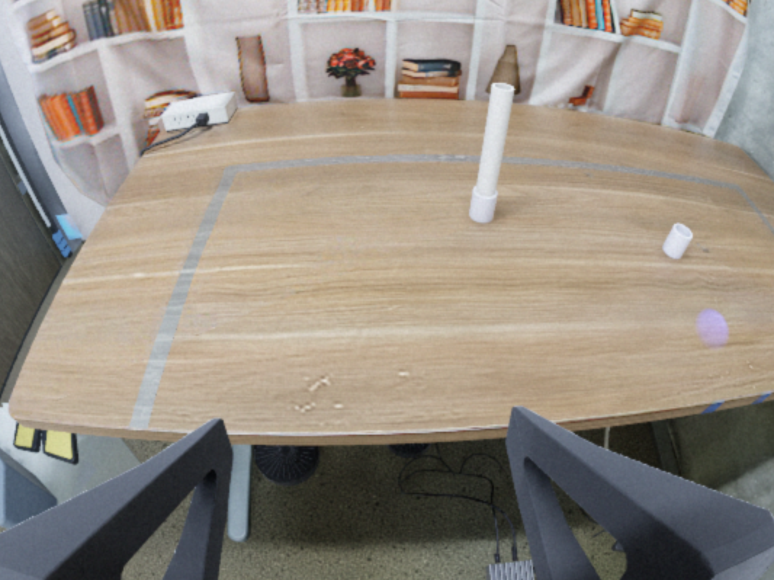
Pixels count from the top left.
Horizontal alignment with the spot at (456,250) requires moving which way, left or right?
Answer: Right
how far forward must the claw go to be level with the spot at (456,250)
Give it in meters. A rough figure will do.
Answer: 0.41 meters
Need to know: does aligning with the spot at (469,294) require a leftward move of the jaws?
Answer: No
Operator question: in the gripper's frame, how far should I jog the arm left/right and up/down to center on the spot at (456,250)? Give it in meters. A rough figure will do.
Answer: 0.11 meters to the right and 0.08 meters down
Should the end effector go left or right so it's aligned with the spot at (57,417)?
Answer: Left
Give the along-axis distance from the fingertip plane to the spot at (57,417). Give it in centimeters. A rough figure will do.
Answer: 22 centimeters
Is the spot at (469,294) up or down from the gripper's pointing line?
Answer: Down
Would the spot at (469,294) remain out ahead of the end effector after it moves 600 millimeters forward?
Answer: No
